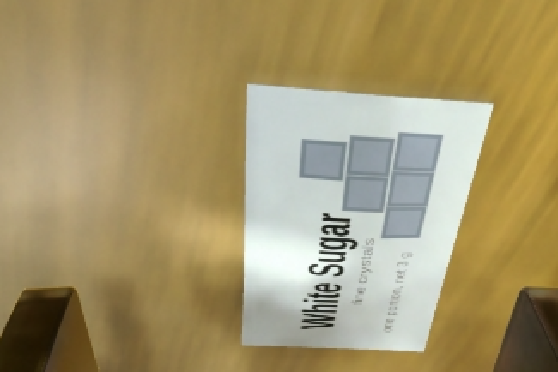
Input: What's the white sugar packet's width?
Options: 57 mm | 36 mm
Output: 36 mm
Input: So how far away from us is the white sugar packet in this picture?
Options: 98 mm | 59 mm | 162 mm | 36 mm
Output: 98 mm
